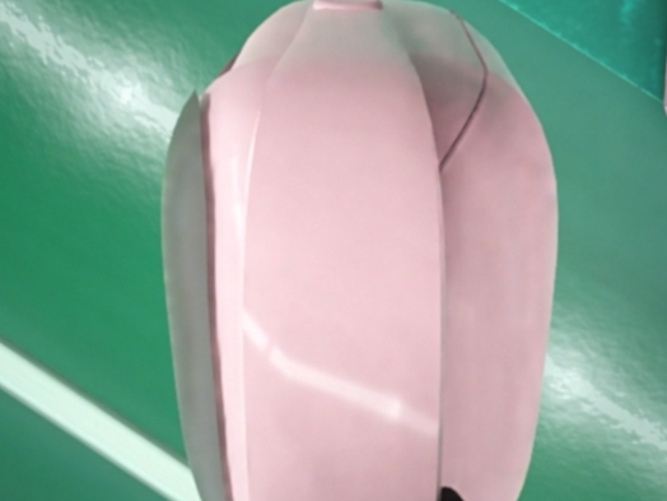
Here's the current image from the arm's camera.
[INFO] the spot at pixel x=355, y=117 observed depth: 4 inches
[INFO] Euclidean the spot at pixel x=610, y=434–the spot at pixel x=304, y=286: 16 inches
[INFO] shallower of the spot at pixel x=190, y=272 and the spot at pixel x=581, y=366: The spot at pixel x=190, y=272
